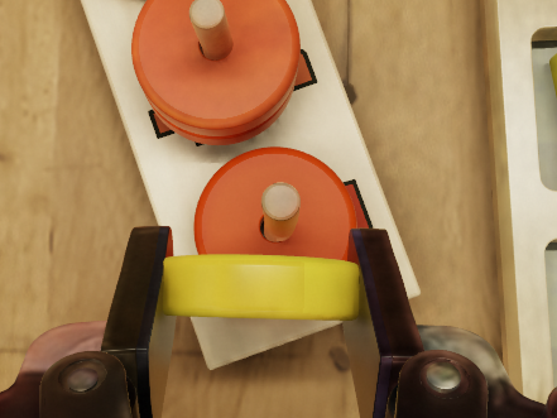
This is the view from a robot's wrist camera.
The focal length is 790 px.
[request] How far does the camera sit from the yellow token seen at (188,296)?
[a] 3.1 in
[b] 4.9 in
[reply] b
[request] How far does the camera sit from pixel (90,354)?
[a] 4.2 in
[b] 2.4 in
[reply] a
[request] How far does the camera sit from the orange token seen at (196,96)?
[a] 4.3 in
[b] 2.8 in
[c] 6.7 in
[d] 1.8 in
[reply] c
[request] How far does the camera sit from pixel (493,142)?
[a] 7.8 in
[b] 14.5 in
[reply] a
